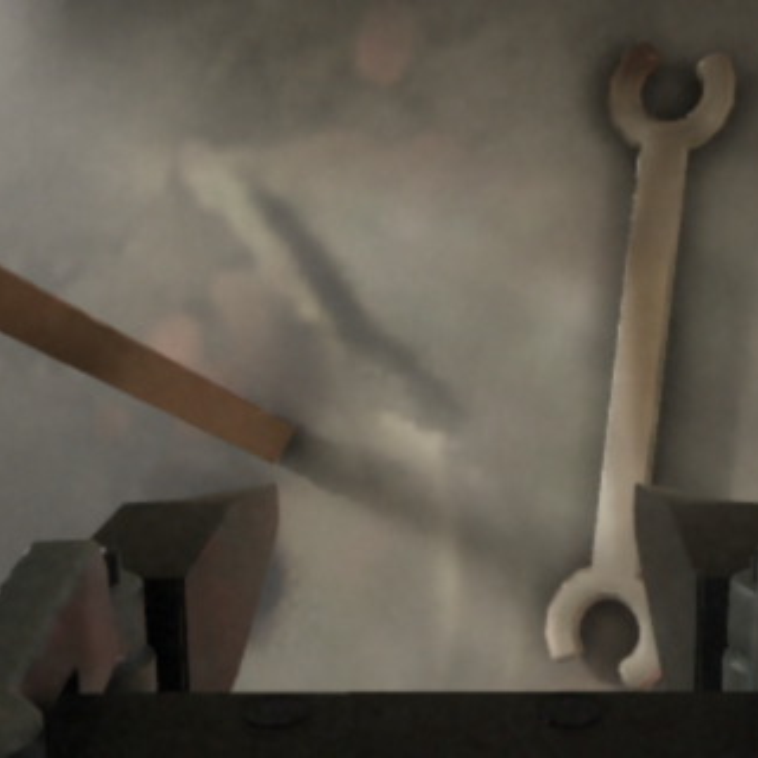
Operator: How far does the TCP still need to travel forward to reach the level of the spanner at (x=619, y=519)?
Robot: 18.4 centimetres
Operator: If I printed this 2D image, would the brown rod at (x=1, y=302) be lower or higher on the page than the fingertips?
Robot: higher
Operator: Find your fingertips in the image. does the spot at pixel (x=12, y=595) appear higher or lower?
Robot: lower
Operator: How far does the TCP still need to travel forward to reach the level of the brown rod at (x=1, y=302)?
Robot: 12.5 centimetres
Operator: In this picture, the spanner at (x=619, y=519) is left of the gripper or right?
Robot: right
